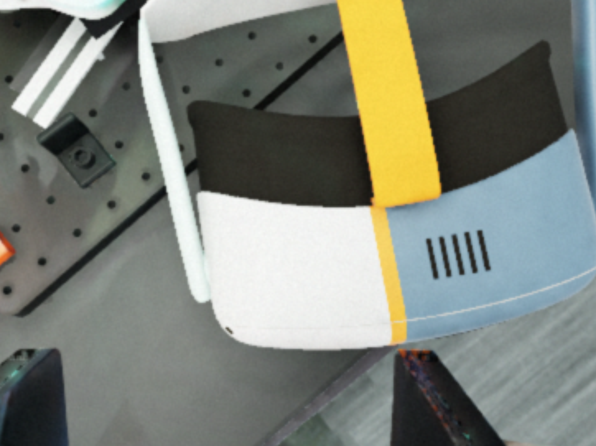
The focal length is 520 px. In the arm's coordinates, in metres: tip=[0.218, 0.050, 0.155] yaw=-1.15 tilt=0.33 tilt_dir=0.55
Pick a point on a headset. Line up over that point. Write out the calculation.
Headset: at (363, 269)
Spot straight below the gripper: (272, 347)
Error right in the image: about 0.036 m
Error up in the image: about 0.032 m
Image right, in the arm's axes = (cos(yaw), sin(yaw)) = (cos(-1.15), sin(-1.15)) = (0.408, -0.913)
Image up, in the arm's axes = (-sin(yaw), cos(yaw)) = (0.913, 0.408)
Move = error right * image right + error up * image up = 0.036 * (0.408, -0.913) + 0.032 * (0.913, 0.408) = (0.044, -0.020) m
Target = tip + move = (0.218, 0.050) + (0.044, -0.020) = (0.262, 0.030) m
Distance to move = sqrt(0.044^2 + (-0.020)^2) = 0.048 m
Lined up to begin with (within 0.02 m)? 0.048 >= 0.02, so no
